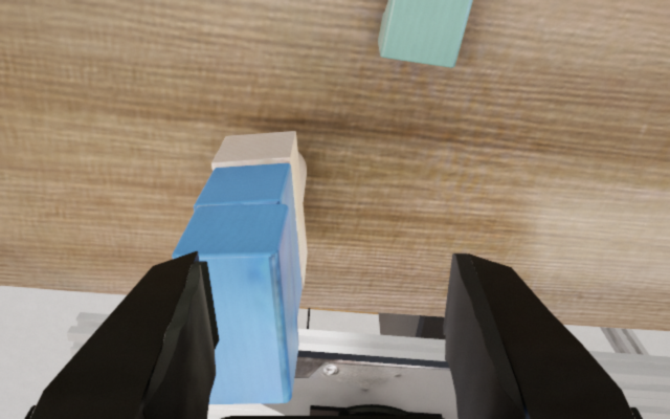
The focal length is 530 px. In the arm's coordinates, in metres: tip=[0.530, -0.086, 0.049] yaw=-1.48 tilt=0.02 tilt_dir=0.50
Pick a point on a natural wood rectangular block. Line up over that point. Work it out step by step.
Natural wood rectangular block: at (267, 154)
Spot straight below the gripper: (335, 96)
Offset right in the picture: about -0.026 m
Offset up in the picture: about -0.006 m
Picture right, in the arm's axes = (cos(yaw), sin(yaw)) = (cos(-1.48), sin(-1.48)) = (0.091, -0.996)
Picture up, in the arm's axes = (-sin(yaw), cos(yaw)) = (0.996, 0.091)
Move = offset right * picture right + offset up * picture up = -0.026 * (0.091, -0.996) + (-0.006) * (0.996, 0.091) = (-0.008, 0.025) m
Target = tip + move = (0.530, -0.086) + (-0.008, 0.025) = (0.522, -0.061) m
Length of the move = sqrt((-0.008)^2 + 0.025^2) = 0.026 m
Lined up before moving (within 0.02 m)? 0.026 >= 0.02, so no
